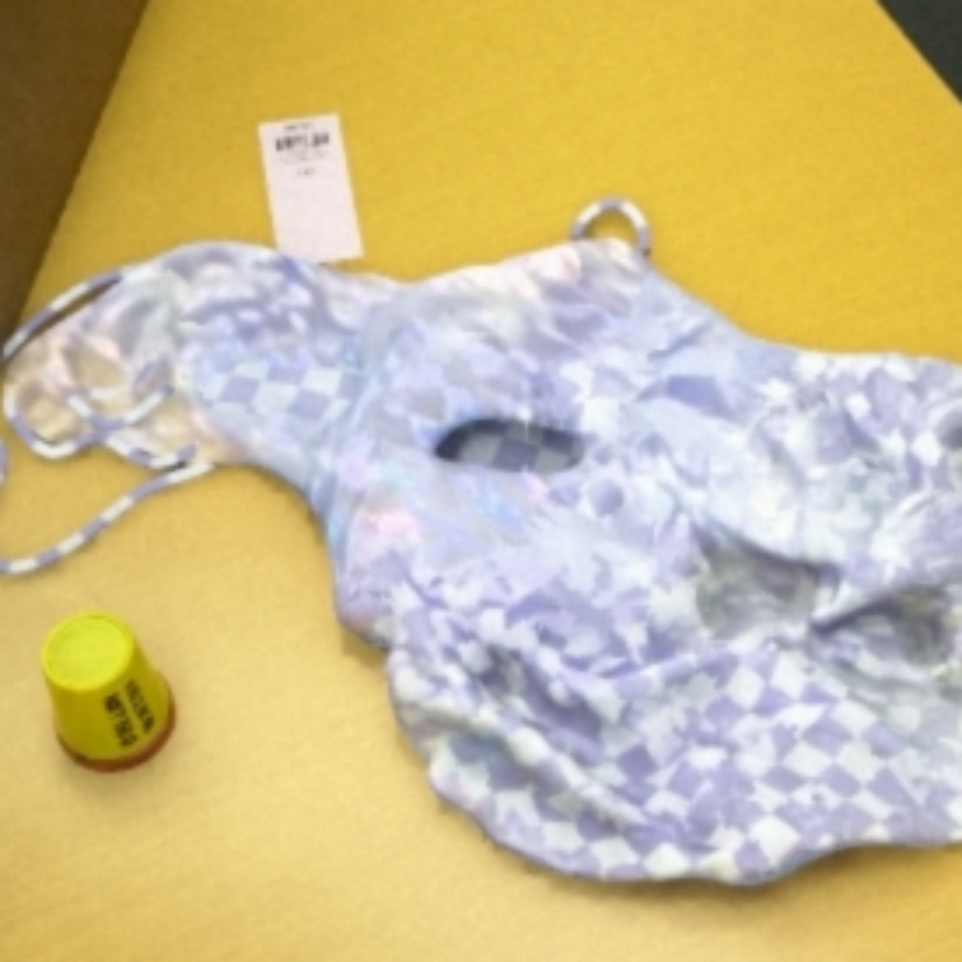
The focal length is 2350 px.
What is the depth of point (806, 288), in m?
1.118
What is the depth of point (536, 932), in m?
0.924
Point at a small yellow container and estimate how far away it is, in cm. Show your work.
Position in the image: (99, 704)
Opposite edges: (80, 614), (127, 755)
Apparent size = √((127 − 80)² + (755 − 614)²) = 149 px
Real size ≈ 6.2 cm
Depth = focal length × real size ÷ apparent size = 2350 × 6.2 ÷ 149 = 97.8 cm
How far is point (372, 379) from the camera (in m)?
1.062
